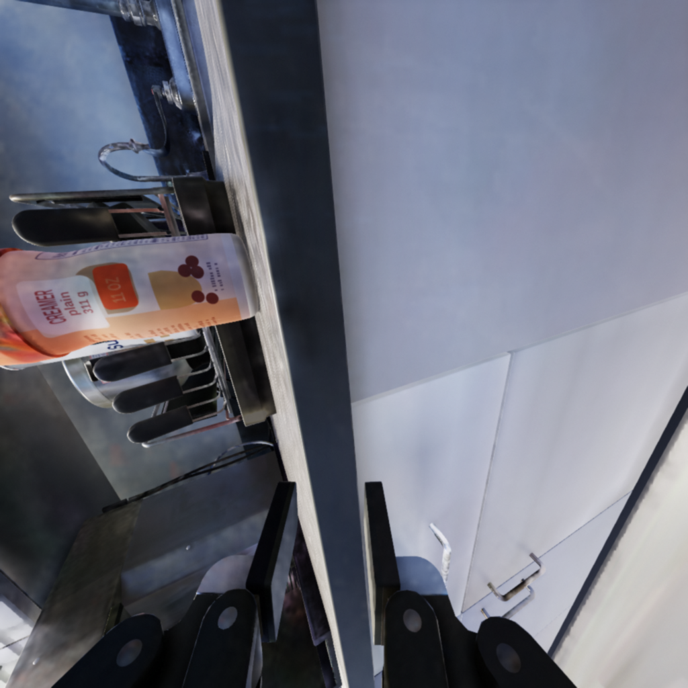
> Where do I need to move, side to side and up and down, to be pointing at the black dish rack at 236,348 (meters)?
0.122 meters to the left and 0.003 meters up.
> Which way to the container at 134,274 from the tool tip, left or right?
Left.
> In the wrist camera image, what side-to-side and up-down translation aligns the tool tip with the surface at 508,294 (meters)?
I'd say 0.142 meters to the right and 0.071 meters up.
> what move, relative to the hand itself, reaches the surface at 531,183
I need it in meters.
0.139 meters to the right, 0.150 meters up and 0.124 meters forward to get there.
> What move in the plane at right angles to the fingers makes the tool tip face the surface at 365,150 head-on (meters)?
0.016 meters to the right and 0.150 meters up, then it's aligned.
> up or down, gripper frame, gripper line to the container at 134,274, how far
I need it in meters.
Should be 0.087 meters up.
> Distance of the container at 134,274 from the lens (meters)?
I'd estimate 0.171 meters.
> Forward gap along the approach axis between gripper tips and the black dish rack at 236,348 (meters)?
Roughly 0.214 meters ahead of the tips.
